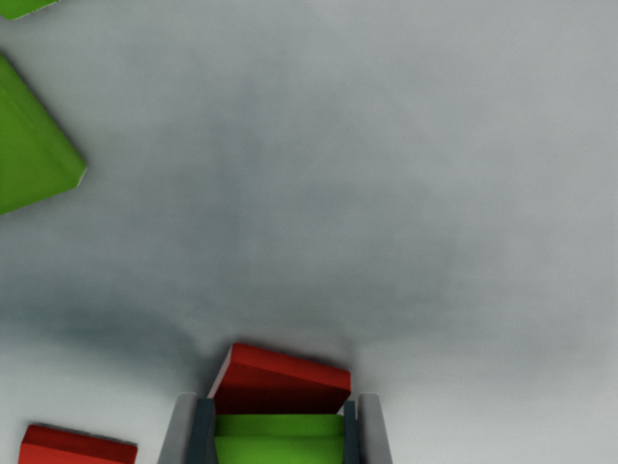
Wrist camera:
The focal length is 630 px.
### Is pixel (261, 335) nearer the camera than pixel (362, 12) is? True or false?
false

### What distance is pixel (405, 160) from the camera at in centimetres? Roughly is fine.
10 cm

### I'd like the distance from the camera to pixel (588, 321). (in centimetres) Roughly is fine.
12 cm

### Given pixel (183, 37) and pixel (170, 280), return the one closer to the camera.
pixel (183, 37)

### Camera distance of pixel (136, 22) in centimetres? Roughly is fine.
8 cm

### Based on this photo, what's the distance between pixel (405, 160) and pixel (588, 321) in centimetres? Roughly is fine.
5 cm

